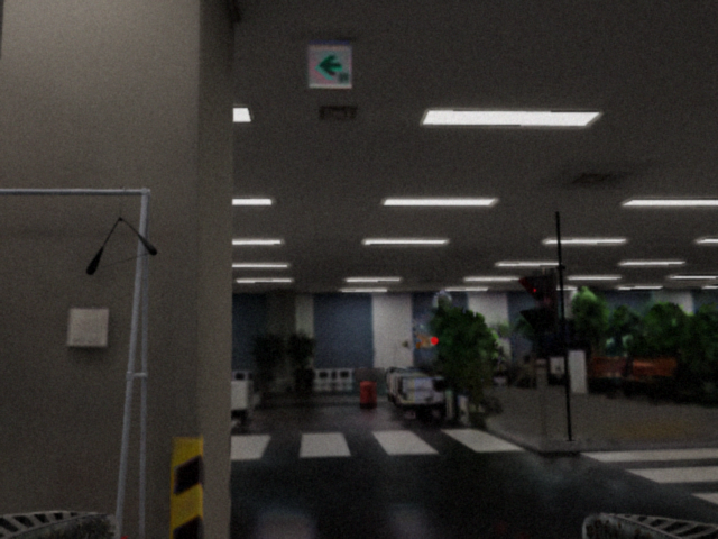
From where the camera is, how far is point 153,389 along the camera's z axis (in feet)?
6.590

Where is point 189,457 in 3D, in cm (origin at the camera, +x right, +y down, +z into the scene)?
(-54.2, 59.9, 197.2)

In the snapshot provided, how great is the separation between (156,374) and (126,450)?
37.5 cm

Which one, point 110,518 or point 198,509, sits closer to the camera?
point 110,518

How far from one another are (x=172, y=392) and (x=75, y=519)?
2011 mm

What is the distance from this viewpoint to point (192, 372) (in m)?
2.022

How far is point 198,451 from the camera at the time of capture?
1.977 m

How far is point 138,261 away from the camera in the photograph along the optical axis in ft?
5.921

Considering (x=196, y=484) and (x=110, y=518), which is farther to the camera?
(x=196, y=484)

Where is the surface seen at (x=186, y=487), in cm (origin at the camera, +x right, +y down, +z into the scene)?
(-54.5, 69.1, 196.0)

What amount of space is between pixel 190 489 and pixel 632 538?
204.6 cm

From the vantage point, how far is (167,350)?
6.651 ft

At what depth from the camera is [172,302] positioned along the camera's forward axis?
6.722 feet

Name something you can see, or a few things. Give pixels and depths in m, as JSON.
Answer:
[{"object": "rack", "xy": [143, 430], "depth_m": 1.872}]

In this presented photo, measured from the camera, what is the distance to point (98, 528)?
0.117 metres

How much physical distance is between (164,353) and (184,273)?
269 mm

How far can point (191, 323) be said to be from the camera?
6.702ft

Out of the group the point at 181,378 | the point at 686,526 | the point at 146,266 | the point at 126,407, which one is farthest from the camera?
the point at 181,378
